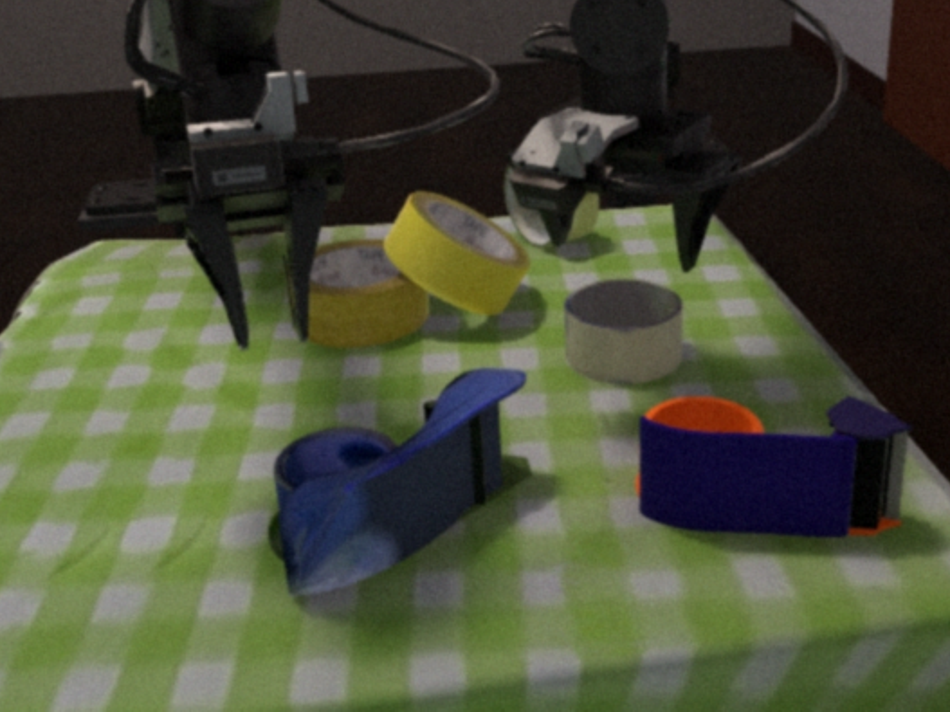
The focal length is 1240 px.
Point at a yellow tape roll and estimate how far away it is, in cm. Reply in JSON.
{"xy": [475, 278], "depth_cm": 91.9}
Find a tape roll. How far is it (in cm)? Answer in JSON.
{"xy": [648, 346], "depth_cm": 85.4}
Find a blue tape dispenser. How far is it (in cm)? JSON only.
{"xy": [401, 500], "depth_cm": 67.7}
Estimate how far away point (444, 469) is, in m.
0.701
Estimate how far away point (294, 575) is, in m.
0.661
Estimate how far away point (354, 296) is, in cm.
91.0
